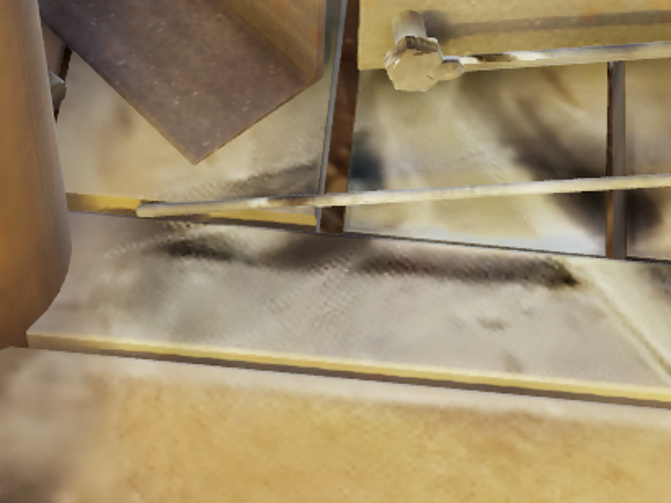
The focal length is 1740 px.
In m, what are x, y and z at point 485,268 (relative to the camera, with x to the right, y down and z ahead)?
(0.034, 0.004, 0.398)

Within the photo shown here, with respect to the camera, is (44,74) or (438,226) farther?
(438,226)

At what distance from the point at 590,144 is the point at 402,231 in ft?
0.174

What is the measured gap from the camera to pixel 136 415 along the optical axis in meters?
0.377

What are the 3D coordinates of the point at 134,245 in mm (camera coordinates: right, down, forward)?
(-46, -1, 398)

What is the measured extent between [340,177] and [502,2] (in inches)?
33.42

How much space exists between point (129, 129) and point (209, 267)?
4.2cm

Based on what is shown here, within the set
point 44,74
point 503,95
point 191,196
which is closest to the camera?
point 44,74

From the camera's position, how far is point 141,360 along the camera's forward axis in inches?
15.16

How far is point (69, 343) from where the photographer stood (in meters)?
0.387

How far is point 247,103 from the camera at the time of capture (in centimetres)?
41.6

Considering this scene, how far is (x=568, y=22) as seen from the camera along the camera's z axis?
1.378 feet

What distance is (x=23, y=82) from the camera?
323 mm

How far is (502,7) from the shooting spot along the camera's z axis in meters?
0.414

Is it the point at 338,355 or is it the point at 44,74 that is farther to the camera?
the point at 338,355

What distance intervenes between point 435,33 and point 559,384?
92mm

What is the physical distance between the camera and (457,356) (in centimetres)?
38.5
